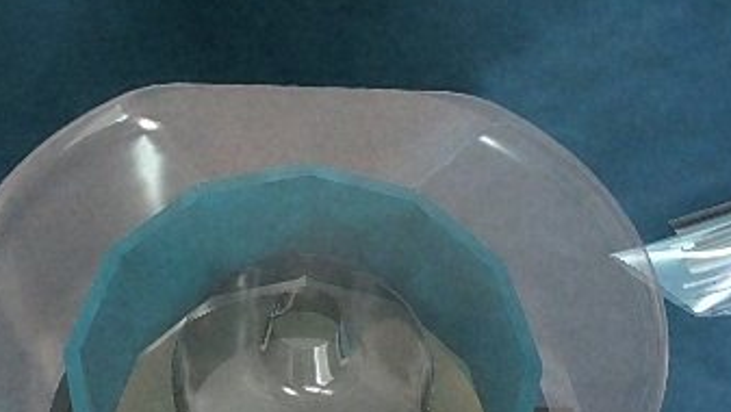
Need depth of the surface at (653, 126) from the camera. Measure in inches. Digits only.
6.7
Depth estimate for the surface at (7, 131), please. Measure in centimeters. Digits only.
17.0
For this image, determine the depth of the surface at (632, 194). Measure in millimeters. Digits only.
180
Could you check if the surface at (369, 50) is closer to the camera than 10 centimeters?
nope
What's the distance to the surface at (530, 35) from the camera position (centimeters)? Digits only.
15.6
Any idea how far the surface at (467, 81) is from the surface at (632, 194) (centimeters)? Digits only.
3.2
